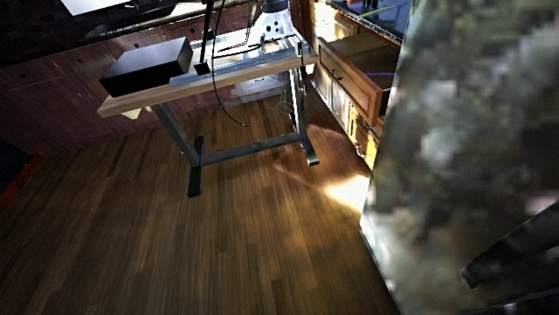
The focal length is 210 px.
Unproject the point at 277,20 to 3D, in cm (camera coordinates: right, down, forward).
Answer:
(-1.1, -66.1, 101.8)

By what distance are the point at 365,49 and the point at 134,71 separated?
1.08 m

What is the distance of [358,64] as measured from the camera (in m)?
0.97

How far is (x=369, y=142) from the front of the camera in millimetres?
1205

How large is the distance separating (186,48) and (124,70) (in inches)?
12.66

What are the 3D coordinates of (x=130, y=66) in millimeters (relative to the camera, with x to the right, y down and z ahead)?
(-700, -429, 990)

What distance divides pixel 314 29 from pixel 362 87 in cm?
107.5

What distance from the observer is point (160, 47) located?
1.11 meters

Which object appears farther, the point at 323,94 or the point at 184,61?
the point at 323,94

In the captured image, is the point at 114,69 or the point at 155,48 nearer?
the point at 114,69

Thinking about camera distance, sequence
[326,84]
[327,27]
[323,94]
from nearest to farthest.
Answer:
[327,27], [326,84], [323,94]

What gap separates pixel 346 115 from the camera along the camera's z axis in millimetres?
1416

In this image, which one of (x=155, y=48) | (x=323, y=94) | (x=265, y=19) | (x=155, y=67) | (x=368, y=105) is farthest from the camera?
(x=323, y=94)

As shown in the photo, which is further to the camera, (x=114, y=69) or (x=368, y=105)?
(x=114, y=69)

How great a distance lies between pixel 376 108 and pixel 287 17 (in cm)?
70.4

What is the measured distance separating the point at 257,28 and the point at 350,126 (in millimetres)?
805

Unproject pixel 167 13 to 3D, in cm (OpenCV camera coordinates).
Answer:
(-103.1, -132.0, 193.5)

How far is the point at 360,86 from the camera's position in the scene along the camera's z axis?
718 millimetres

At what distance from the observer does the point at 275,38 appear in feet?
3.45

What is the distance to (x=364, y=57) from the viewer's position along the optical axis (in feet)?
3.31

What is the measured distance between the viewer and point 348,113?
54.03 inches

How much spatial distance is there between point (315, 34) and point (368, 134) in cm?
90.8

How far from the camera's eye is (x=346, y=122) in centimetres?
145.3
